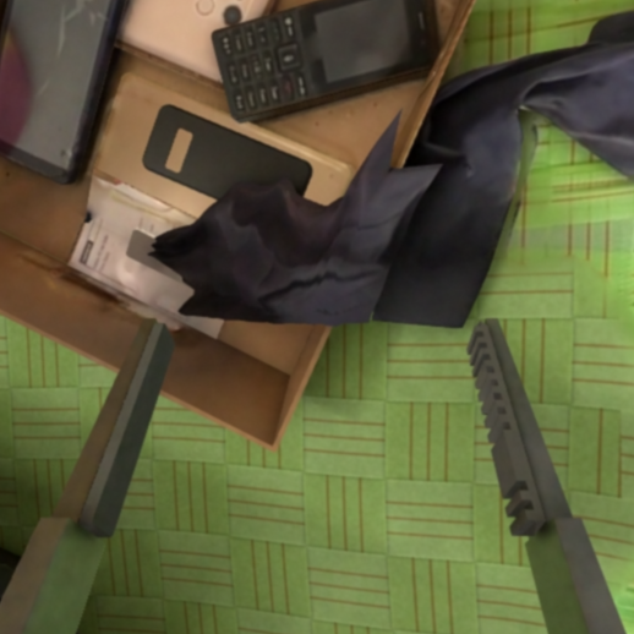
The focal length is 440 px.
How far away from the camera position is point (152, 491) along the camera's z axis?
0.35 m

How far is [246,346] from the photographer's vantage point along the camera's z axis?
31.8 centimetres

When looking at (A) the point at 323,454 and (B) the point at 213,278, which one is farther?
(A) the point at 323,454

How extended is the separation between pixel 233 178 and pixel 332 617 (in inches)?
12.97

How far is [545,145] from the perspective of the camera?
0.857 ft

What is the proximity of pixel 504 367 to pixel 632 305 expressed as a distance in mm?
206

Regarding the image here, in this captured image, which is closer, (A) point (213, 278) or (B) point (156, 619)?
(A) point (213, 278)

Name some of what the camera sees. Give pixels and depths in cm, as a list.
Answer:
- cream rounded rectangle [126,142]: 29.9 cm
- dark smartphone [36,66]: 29.3 cm
- black keypad phone [293,54]: 26.0 cm
- white printed paper [111,205]: 30.9 cm
- black back cover [209,165]: 28.8 cm

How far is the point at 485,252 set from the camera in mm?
258

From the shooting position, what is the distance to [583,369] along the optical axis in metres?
0.28

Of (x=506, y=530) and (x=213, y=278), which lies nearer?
(x=213, y=278)

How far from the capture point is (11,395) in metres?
0.36

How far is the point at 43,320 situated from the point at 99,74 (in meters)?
0.17

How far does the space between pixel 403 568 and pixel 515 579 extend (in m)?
0.08

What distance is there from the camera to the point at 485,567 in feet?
1.05

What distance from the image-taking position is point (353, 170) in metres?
0.28

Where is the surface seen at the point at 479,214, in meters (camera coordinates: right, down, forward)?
(0.096, -0.061, 0.248)

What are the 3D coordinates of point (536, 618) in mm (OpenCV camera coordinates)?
(156, 210, 318)
